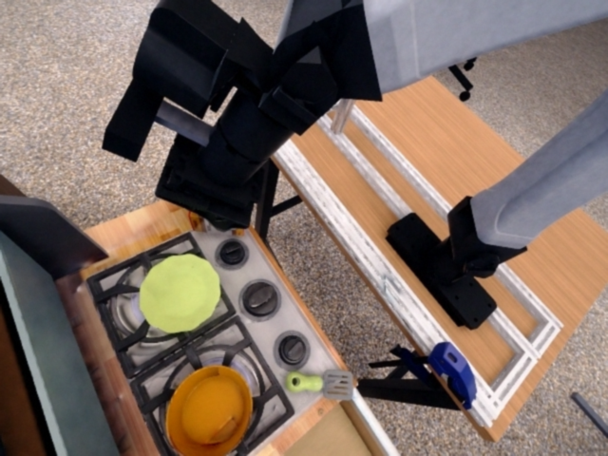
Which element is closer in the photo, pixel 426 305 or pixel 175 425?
pixel 175 425

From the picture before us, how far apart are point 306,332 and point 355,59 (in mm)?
330

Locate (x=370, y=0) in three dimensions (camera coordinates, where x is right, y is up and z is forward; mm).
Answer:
(33, 112, 140)

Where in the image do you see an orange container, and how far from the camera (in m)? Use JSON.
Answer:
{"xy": [213, 397], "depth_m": 0.313}

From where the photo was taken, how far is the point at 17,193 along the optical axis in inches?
33.91

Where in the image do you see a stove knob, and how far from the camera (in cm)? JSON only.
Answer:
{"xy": [256, 293], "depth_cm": 37.6}

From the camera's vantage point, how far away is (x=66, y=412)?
0.207m

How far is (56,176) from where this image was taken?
98.7 cm

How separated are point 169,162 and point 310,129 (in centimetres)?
38.1

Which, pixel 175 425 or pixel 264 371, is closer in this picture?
pixel 175 425

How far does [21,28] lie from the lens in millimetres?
1276

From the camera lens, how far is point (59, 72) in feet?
3.947

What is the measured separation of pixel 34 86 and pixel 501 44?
1.624 metres

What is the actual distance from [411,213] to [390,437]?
71.4 centimetres

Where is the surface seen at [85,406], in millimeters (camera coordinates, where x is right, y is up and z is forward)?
(-190, -155, 246)

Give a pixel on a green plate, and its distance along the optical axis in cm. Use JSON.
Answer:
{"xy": [187, 304], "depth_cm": 35.1}

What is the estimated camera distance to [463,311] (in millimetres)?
432

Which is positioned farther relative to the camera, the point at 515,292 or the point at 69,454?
the point at 515,292

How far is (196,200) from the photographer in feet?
0.927

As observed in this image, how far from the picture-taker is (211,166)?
0.878 ft
